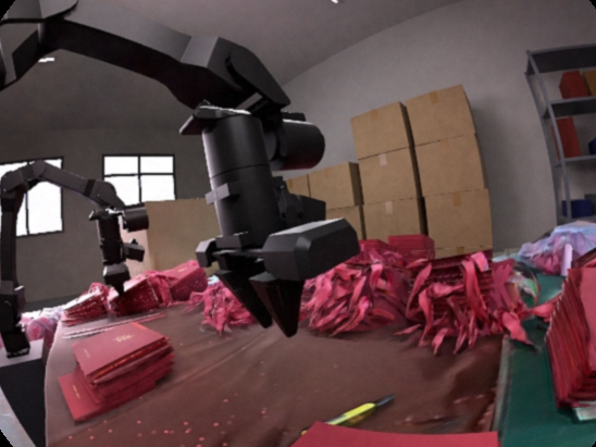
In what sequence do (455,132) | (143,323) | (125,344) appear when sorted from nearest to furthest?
(125,344) < (143,323) < (455,132)

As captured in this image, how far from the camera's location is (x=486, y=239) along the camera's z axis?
1410 millimetres

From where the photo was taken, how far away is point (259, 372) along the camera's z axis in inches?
12.54

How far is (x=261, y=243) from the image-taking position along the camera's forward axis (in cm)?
20.1

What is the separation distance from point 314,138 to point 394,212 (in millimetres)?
1835

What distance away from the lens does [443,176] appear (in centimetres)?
162.0

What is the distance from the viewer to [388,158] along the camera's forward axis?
1912mm

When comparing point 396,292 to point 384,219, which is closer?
point 396,292

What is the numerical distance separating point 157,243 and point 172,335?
67.4cm

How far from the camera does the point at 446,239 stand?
64.07 inches

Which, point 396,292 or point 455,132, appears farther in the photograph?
point 455,132

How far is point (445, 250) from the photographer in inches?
63.85

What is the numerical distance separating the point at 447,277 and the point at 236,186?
34.1 cm

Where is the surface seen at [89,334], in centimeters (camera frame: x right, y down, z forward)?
(-51.0, 26.9, 42.2)

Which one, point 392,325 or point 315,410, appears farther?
point 392,325

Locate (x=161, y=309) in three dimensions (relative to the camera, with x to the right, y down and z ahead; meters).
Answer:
(-0.404, 0.253, 0.639)

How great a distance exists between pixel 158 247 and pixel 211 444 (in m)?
1.00

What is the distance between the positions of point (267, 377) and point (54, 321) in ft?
2.67

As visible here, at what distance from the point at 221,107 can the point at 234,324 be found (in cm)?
44.5

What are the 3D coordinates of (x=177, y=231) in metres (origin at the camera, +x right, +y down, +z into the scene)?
(-0.565, 0.035, 1.090)

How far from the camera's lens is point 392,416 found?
189 mm

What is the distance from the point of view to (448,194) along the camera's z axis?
158.7cm

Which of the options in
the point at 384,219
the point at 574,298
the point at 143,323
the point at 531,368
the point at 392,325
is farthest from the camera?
the point at 384,219
